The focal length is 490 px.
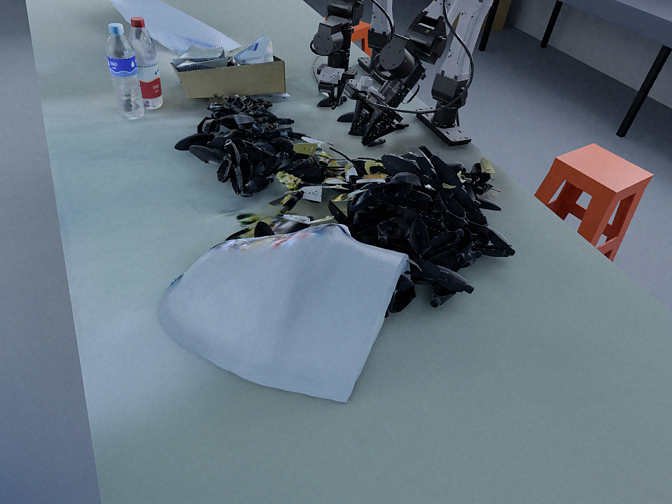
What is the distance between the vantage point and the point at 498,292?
91.0 cm

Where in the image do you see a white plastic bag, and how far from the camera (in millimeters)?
(236,295), 750 millimeters

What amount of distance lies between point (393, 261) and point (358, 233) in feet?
0.584

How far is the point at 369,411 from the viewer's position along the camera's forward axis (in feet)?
2.293

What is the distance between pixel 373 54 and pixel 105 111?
2.763 ft

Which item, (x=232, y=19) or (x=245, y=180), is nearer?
(x=245, y=180)

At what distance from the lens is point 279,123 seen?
1.307 m

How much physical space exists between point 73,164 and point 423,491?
38.25 inches

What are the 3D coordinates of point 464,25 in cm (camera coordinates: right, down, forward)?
(31.4, -55.2, 118.7)

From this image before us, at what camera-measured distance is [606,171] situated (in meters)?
1.830

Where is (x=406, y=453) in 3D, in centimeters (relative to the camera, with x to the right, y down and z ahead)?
(9.5, 27.1, 65.7)

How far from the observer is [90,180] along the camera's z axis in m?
1.043

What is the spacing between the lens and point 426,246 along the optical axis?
898mm

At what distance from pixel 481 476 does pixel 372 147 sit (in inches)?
33.75

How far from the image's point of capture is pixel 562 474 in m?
0.656

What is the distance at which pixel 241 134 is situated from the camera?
1.199 m

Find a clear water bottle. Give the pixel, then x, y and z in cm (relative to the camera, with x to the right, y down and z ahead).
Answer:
(128,87), at (-50.7, -40.3, 119.3)

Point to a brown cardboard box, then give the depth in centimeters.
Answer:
(211, 86), 131.4 centimeters

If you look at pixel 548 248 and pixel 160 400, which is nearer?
pixel 160 400

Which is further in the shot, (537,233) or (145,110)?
(145,110)
